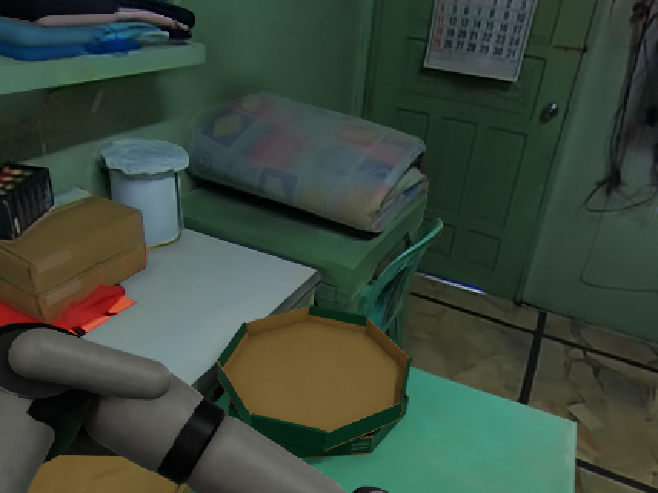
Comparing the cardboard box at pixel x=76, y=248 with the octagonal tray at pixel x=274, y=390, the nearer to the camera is the octagonal tray.
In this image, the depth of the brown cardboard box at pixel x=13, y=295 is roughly 109.4 cm.
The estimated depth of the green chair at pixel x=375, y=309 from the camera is 181.4 cm.
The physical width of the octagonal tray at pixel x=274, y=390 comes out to 33.0 cm.
